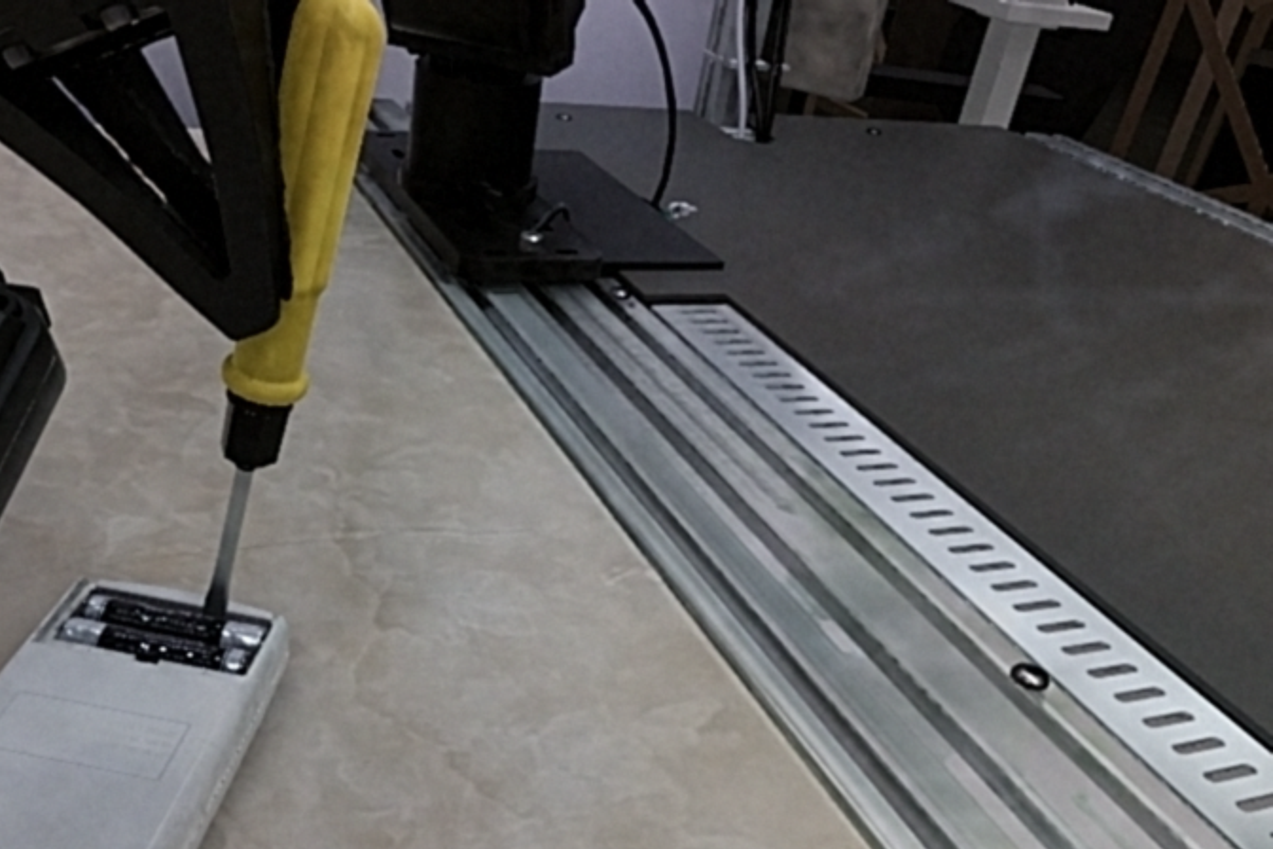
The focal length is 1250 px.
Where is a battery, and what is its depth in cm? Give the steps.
Pixel: (186, 649)
Edges: (62, 630), (246, 666)
Span in pixels = sqrt((246 - 62)^2 + (666 - 630)^2) = 187 px
Real span ≈ 4.3 cm
Depth = focal length * real span / span in pixels = 1250 * 4.3 / 187 = 28.7 cm
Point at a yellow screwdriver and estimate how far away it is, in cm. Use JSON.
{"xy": [309, 146], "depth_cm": 23.6}
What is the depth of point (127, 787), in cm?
24.4
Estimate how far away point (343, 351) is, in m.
0.475
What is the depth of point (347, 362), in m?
0.467
